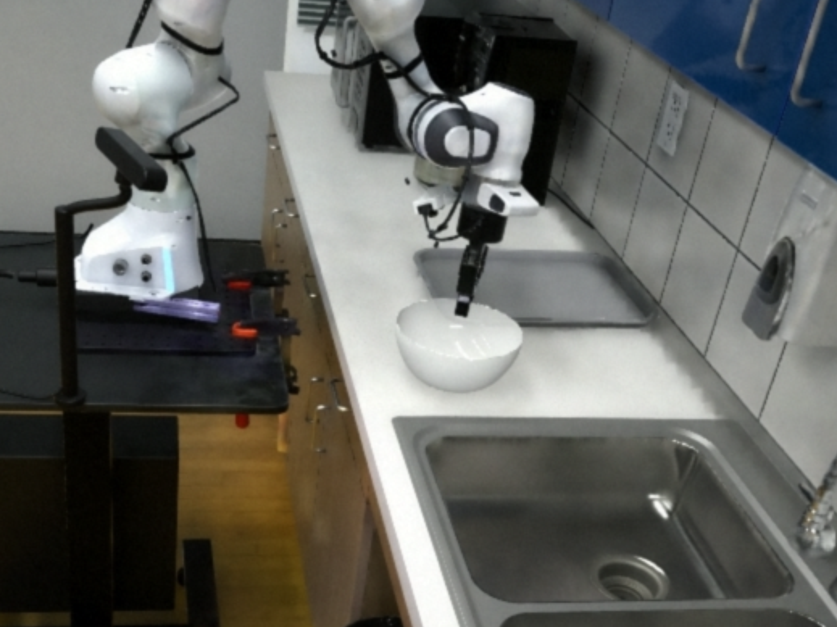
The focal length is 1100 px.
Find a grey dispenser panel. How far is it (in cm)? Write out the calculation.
Location: (768, 318)
Opposite edges: (754, 335), (793, 238)
Apparent size = sqrt((793 - 754)**2 + (335 - 238)**2) = 105 px
True size ~ 14.2 cm
Distance = focal length * true size / apparent size = 1100 * 14.2 / 105 = 148.8 cm
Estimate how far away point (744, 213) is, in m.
1.76
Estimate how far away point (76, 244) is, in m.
2.07
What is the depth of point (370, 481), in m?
1.73
